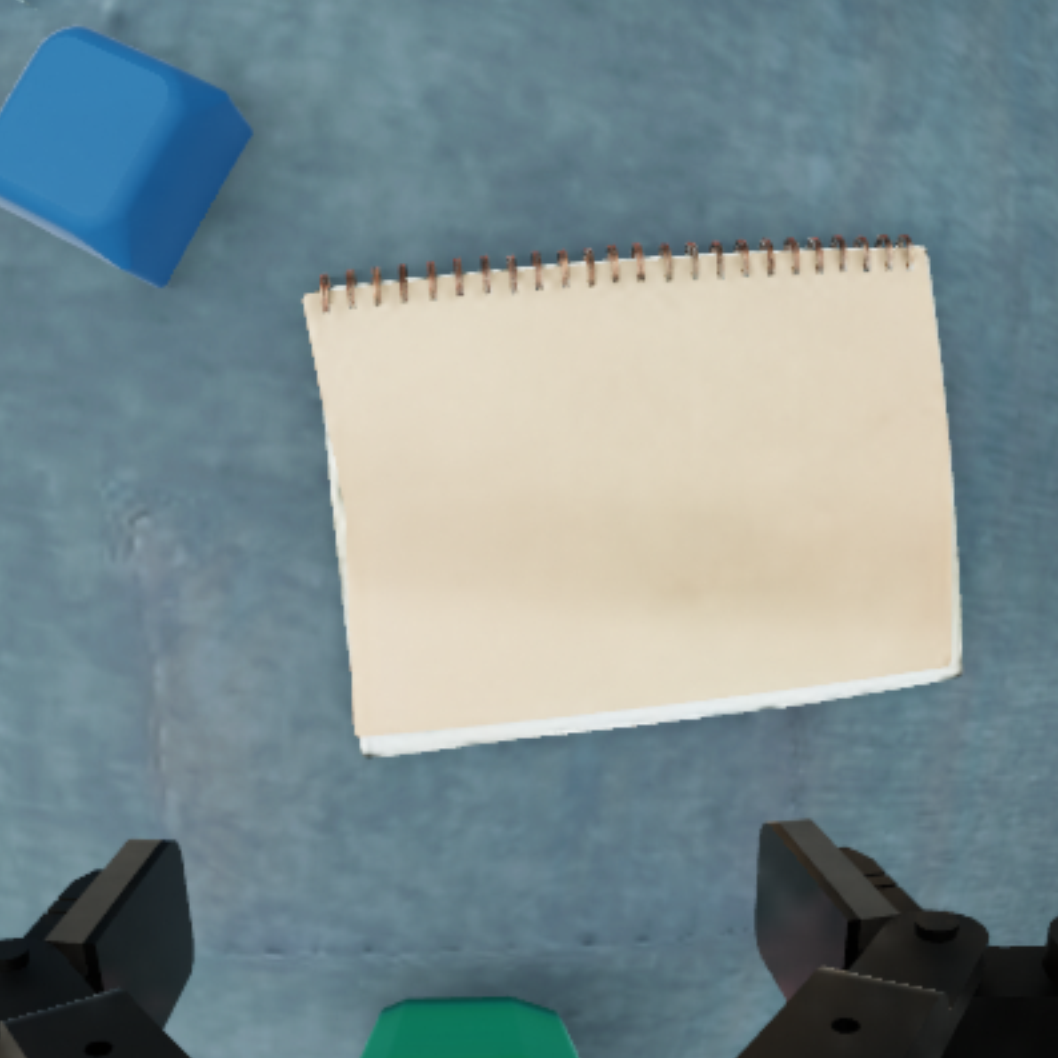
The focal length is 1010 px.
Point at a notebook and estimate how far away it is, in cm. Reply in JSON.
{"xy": [619, 459], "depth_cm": 32.2}
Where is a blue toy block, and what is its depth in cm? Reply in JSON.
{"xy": [86, 163], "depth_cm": 25.1}
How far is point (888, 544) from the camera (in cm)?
33.2
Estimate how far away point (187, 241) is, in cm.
30.8
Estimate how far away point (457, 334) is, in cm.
31.4
